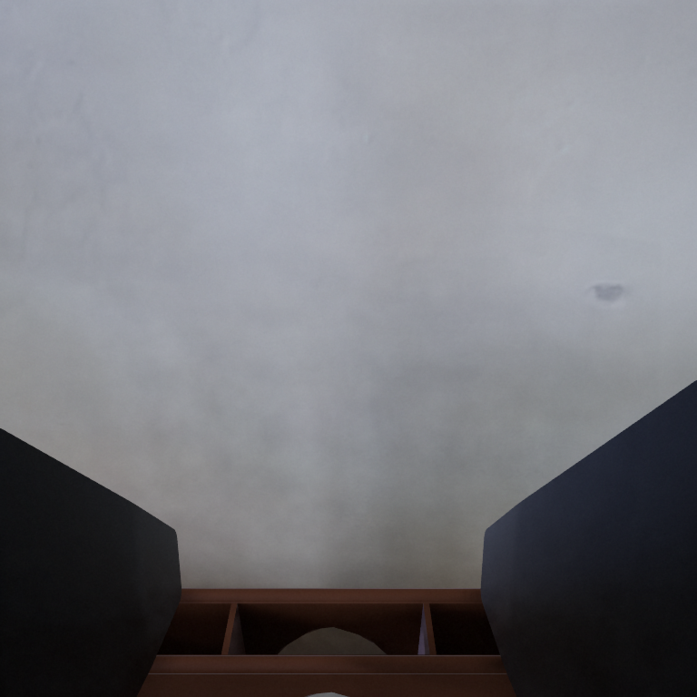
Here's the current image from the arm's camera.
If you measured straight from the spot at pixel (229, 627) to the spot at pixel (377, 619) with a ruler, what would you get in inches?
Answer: approx 1.0 in
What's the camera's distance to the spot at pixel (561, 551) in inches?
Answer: The camera is 2.1 in from the spot at pixel (561, 551).
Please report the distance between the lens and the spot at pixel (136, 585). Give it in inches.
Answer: Roughly 2.6 in.
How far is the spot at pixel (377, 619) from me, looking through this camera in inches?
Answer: 3.9 in, roughly.
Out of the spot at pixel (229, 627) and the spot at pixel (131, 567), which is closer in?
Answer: The spot at pixel (131, 567) is nearer the lens.
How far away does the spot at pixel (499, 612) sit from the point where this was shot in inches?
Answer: Looks like 2.9 in.
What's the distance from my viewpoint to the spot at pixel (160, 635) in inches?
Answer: It's 2.9 in away.
